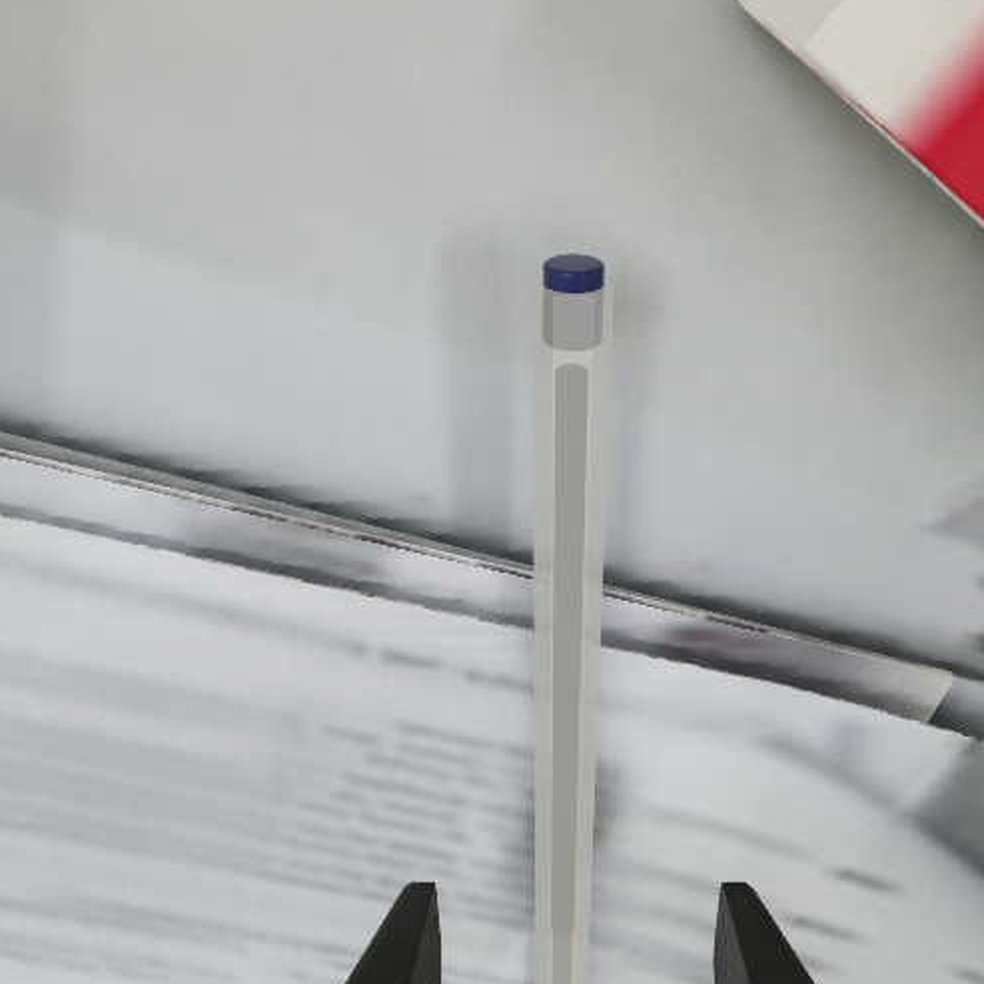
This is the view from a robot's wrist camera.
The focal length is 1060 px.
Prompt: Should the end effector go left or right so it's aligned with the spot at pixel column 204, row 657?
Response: For the spot at pixel column 204, row 657, it's left.

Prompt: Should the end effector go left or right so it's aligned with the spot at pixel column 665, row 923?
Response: For the spot at pixel column 665, row 923, it's right.

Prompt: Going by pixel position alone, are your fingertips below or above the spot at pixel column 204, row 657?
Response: In the frame, the fingertips are below the spot at pixel column 204, row 657.

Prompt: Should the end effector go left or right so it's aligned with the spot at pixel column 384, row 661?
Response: For the spot at pixel column 384, row 661, it's left.

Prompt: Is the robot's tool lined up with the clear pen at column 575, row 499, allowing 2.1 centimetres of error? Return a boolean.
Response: false

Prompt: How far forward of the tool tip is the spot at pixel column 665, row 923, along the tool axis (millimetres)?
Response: Still 23 millimetres.

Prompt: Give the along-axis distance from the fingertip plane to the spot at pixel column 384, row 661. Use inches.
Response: 1 inch more.

